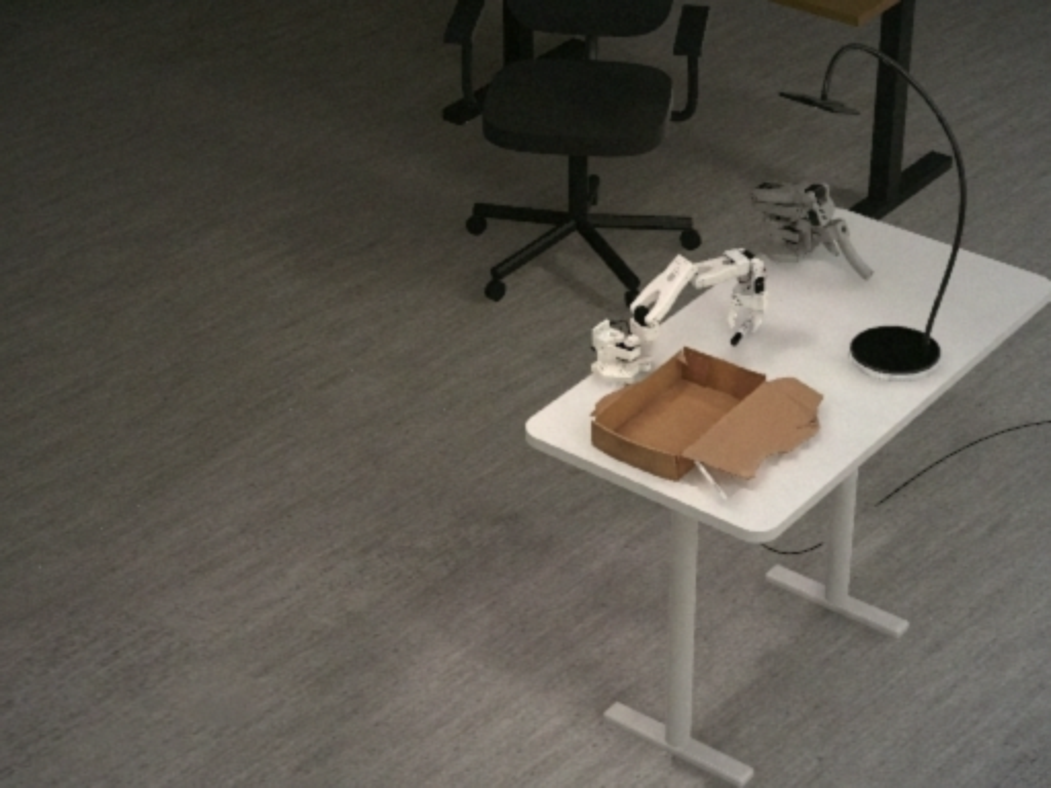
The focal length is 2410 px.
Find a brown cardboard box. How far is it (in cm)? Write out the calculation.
Position in the image: (768, 417)
Edge pixels: (606, 394), (794, 448)
Apparent size = sqrt((794 - 606)^2 + (448 - 394)^2) = 196 px
True size: about 35.9 cm
Distance = focal length * true size / apparent size = 2410 * 35.9 / 196 = 441.4 cm
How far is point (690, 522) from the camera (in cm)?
450.5
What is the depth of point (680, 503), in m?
4.278
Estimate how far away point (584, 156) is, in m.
6.332
